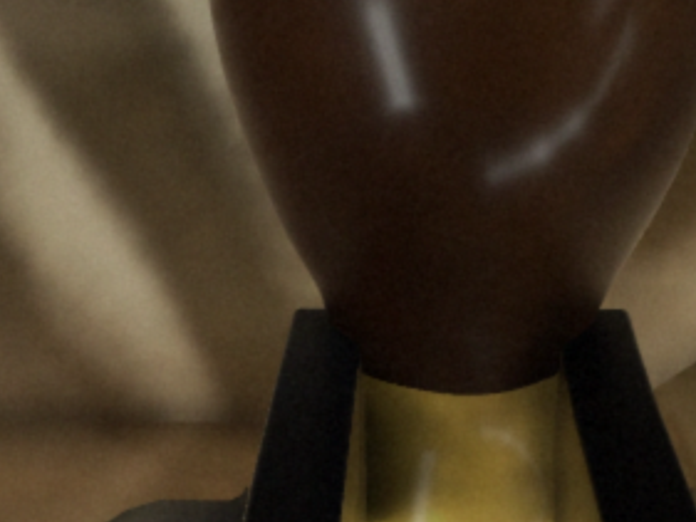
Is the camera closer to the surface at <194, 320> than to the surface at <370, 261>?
No

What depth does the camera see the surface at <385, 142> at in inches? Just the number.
3

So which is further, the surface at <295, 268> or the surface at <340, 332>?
surface at <295, 268>

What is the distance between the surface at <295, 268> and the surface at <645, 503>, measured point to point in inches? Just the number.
3

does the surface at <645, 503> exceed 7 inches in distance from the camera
No

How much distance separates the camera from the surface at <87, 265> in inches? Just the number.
6

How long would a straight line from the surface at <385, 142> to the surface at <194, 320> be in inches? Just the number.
3

